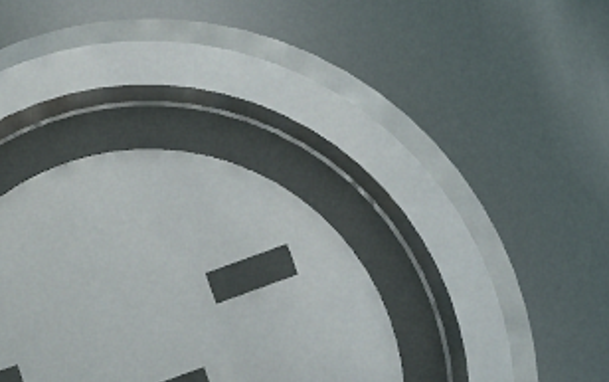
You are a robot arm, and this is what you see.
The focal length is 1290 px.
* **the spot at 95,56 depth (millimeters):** 117
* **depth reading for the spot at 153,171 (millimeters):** 119
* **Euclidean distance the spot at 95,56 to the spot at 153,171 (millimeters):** 12
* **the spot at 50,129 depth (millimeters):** 119
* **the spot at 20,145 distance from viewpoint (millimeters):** 118
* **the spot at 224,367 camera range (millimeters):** 117
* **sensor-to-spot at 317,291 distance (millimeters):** 118
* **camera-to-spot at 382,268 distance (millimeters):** 118
